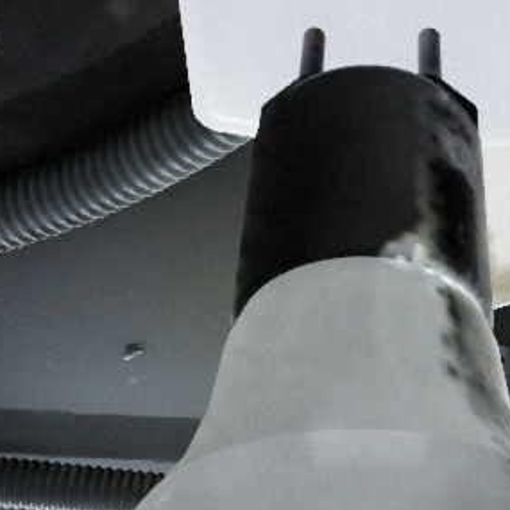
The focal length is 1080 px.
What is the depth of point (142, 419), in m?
0.414
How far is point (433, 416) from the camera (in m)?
0.107
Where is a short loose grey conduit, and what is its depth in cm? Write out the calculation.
Location: (170, 135)
Opposite edges: (70, 152), (99, 218)
Apparent size = sqrt((99 - 70)**2 + (218 - 152)**2) = 72 px
Actual size ~ 2.0 cm
Distance from the camera = focal length * actual size / apparent size = 1080 * 2.0 / 72 = 30.0 cm
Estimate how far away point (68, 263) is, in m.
0.343
